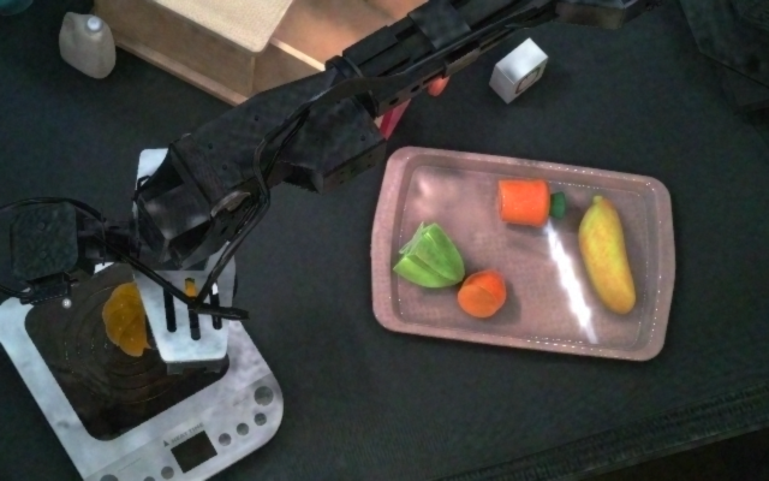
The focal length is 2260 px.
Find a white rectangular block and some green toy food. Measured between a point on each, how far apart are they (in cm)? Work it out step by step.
White rectangular block: pixel (510, 85), depth ≈ 170.9 cm
Green toy food: pixel (421, 259), depth ≈ 163.1 cm
Offset across the image ≈ 14.7 cm
Depth offset = 170.9 - 163.1 = 7.8 cm
Total distance = √(offset across the image² + depth offset²) = √(14.7² + 7.8²) = 16.6 cm
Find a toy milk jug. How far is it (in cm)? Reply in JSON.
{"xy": [95, 43], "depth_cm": 165.8}
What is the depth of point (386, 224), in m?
1.674
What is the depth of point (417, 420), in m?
1.635
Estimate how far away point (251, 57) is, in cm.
163.7
